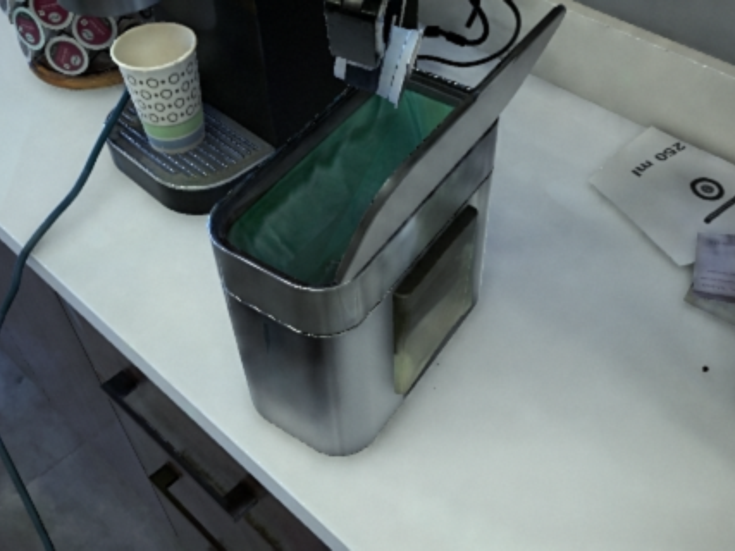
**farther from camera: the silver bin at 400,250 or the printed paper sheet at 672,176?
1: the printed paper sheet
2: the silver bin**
1

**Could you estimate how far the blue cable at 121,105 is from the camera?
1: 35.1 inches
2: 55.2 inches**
1

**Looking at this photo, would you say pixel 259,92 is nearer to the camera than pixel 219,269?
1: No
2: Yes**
1

